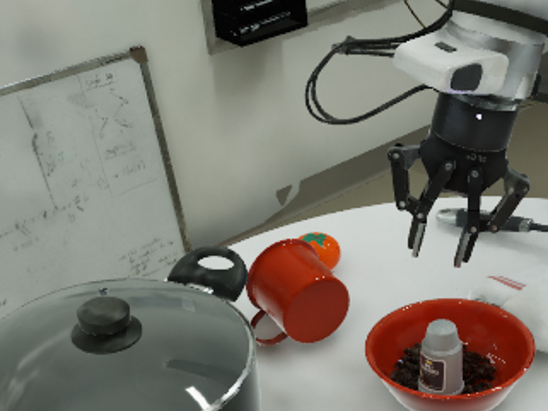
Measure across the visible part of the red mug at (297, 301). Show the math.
Real size ≈ 11.6 cm
Edges: (293, 238), (301, 342)
Size in pixels = √((301 − 293)² + (342 − 238)²) = 104 px
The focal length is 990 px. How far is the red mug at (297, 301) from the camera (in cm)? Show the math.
Distance from the camera = focal length × real size / size in pixels = 990 × 11.6 / 104 = 110.4 cm
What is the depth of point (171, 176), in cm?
240.2
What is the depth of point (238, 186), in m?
2.627
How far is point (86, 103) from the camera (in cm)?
220.8
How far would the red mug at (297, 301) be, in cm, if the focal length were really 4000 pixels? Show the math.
Distance from the camera = focal length × real size / size in pixels = 4000 × 11.6 / 104 = 446.2 cm
